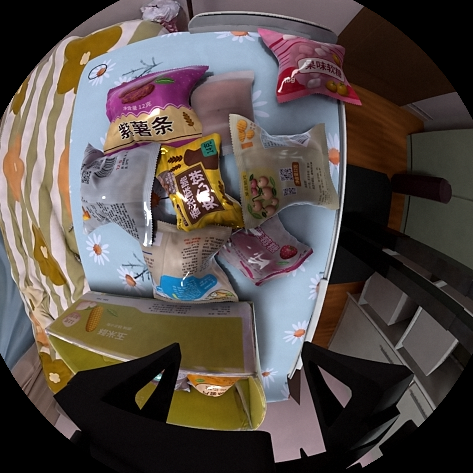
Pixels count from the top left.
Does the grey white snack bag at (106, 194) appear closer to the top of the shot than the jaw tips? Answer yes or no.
Yes.

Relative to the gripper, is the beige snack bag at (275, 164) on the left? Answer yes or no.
No.

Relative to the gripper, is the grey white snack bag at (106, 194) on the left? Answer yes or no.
Yes.

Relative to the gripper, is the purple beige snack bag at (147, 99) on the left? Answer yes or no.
Yes.

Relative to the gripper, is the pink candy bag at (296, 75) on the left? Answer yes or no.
No.

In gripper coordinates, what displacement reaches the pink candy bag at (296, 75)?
2.4 inches to the right, 9.7 inches up and 1.9 inches forward.

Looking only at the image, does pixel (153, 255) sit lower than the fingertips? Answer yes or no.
No.

